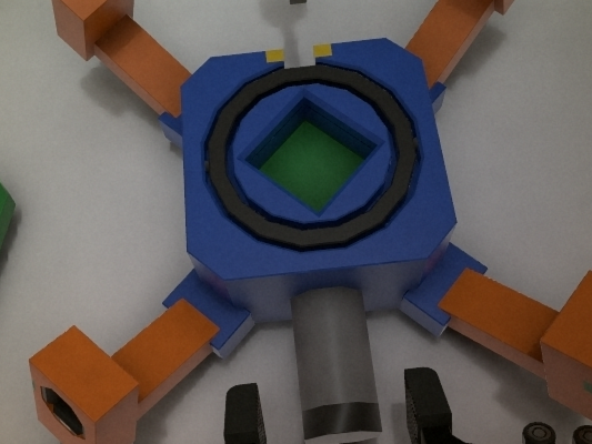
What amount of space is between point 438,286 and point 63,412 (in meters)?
0.104

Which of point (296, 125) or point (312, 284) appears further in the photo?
point (296, 125)

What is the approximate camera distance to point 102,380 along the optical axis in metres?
0.158

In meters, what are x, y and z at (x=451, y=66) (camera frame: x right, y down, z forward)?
(0.050, -0.051, 0.230)

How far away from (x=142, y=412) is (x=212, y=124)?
0.080 meters

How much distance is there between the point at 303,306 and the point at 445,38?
0.328 ft

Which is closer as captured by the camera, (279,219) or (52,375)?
(52,375)

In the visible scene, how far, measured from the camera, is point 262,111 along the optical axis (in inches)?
7.81

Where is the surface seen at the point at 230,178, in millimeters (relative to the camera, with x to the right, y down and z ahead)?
(-18, -12, 196)

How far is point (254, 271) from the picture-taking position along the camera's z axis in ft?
0.587

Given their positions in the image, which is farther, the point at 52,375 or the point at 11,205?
the point at 11,205

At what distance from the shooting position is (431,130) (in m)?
0.194

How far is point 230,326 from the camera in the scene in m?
0.197

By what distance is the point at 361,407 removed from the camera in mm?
179

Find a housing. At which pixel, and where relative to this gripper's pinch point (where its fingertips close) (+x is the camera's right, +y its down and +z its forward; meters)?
[424, 255], offset (0.023, -0.036, -0.001)

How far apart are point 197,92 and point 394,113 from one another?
2.21 inches

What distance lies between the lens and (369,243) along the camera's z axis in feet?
0.593

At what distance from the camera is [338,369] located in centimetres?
18.2
